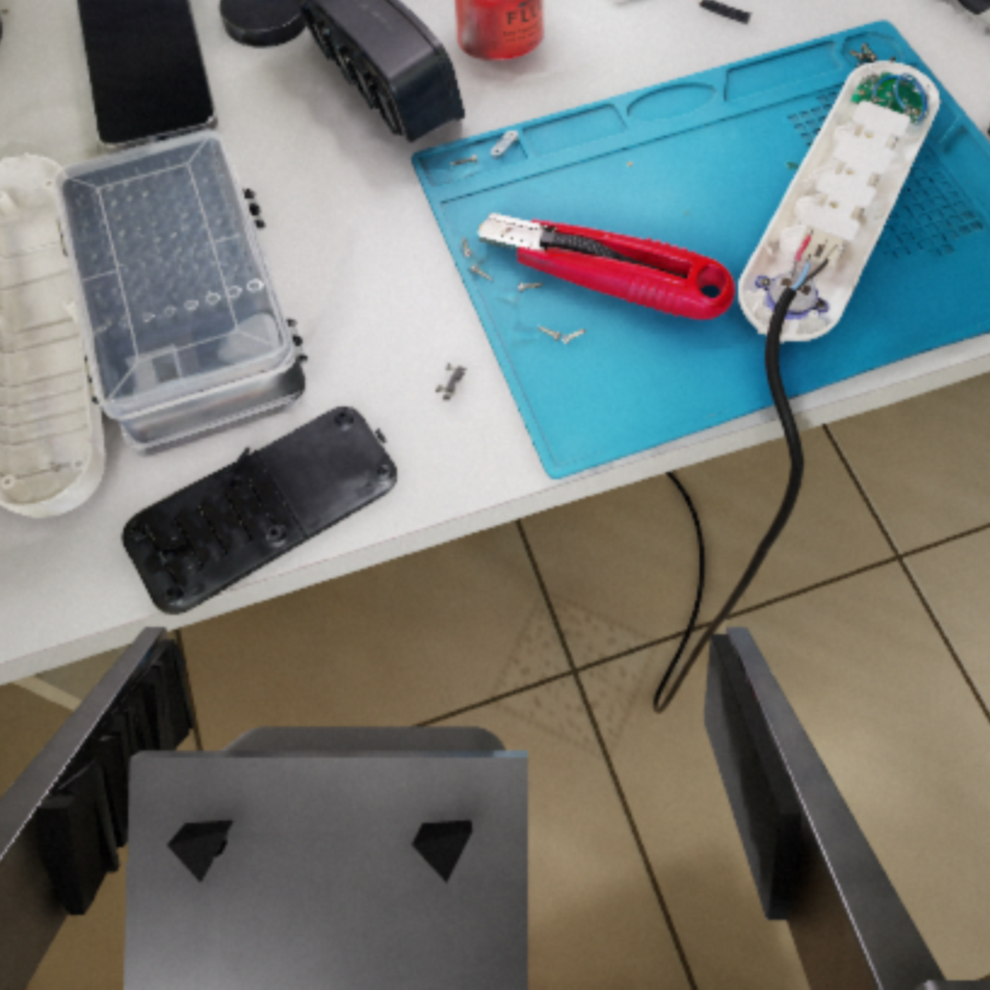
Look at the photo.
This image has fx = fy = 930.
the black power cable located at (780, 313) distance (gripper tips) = 35.0cm
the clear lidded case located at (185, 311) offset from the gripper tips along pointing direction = 29.3cm
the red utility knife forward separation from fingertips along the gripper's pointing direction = 35.3cm
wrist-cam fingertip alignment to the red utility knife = 5.6cm to the right, then 2.8cm up
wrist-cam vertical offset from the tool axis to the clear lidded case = 1.2cm up
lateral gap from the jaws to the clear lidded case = 14.5cm to the left
